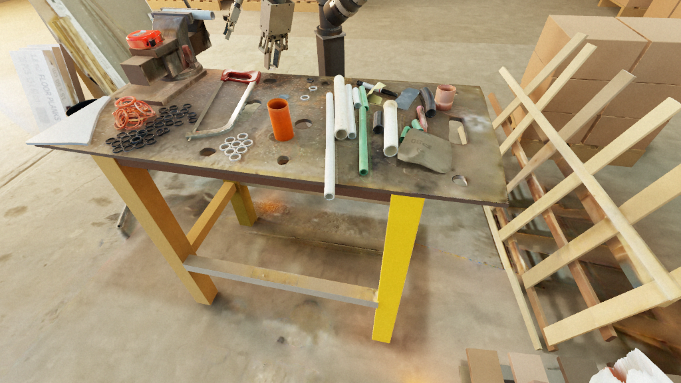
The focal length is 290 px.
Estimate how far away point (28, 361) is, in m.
1.140
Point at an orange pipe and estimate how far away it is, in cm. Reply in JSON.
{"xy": [281, 129], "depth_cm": 70.8}
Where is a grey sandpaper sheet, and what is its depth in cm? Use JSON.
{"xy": [432, 147], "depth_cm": 67.4}
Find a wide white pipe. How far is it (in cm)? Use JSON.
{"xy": [389, 106], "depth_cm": 77.7}
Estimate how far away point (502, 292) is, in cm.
125.3
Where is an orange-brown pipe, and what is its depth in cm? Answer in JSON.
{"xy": [441, 100], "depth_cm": 79.7}
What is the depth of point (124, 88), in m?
0.973
